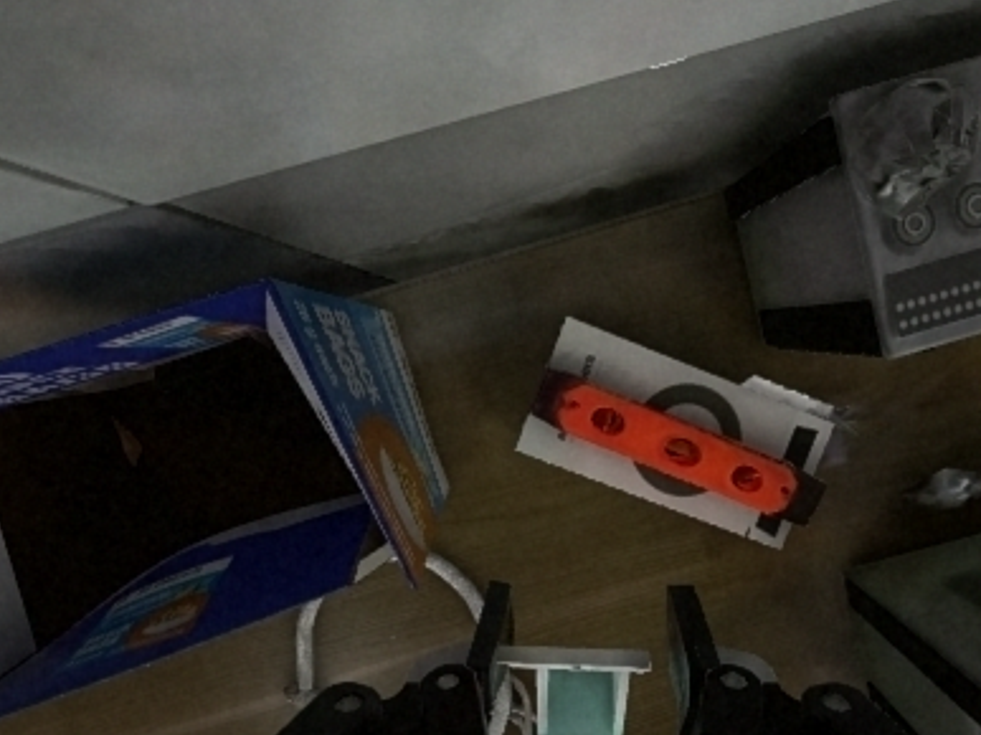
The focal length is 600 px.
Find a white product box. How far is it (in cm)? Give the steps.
Pixel: (675, 394)
Edges: (558, 333), (826, 441)
Size in pixels = √((826 - 558)² + (441 - 333)²) = 289 px
Real size ≈ 23.0 cm
Distance = focal length × real size / size in pixels = 600 × 23.0 / 289 = 47.8 cm
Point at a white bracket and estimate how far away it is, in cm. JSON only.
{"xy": [579, 710], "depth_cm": 28.3}
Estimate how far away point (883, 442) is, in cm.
54.0
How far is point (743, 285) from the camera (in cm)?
51.8
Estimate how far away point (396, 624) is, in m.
0.53
